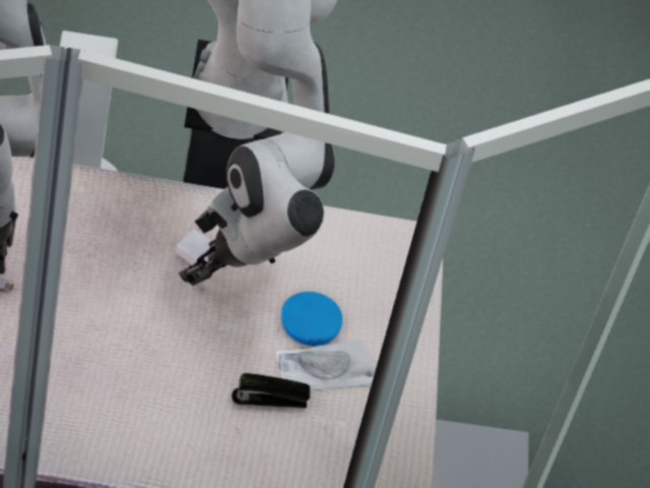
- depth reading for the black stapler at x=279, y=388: 3.88 m
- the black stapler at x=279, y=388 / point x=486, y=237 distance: 1.39 m
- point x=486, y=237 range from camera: 5.18 m
